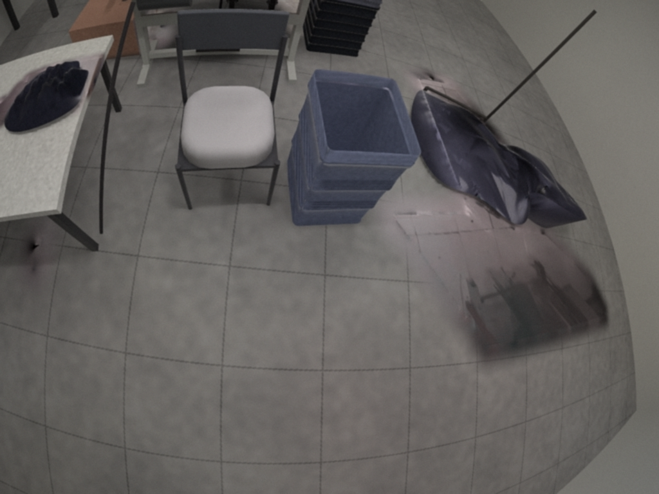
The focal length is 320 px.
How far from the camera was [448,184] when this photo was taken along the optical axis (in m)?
1.864

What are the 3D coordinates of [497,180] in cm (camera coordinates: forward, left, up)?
(181.6, -108.1, 42.9)

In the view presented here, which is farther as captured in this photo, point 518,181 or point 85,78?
point 518,181

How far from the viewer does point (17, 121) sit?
770mm

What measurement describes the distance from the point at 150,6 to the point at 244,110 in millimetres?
893

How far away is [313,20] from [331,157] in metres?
1.498

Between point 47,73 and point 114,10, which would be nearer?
point 47,73

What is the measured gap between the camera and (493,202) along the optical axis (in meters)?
1.903

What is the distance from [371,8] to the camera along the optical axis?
166.0cm

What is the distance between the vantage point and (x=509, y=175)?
1.838m

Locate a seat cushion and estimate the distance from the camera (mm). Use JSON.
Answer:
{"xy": [221, 142], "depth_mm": 1062}

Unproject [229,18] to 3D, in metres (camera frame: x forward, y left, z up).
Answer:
(0.843, 0.340, 0.777)

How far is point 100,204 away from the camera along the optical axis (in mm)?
1163

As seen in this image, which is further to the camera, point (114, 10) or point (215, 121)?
point (114, 10)

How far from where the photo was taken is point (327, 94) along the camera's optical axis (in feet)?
3.972

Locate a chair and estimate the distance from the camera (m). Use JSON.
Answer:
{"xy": [233, 34], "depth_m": 0.915}

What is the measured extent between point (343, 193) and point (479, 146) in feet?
3.656

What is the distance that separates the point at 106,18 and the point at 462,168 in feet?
8.317

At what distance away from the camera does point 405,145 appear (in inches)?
44.94
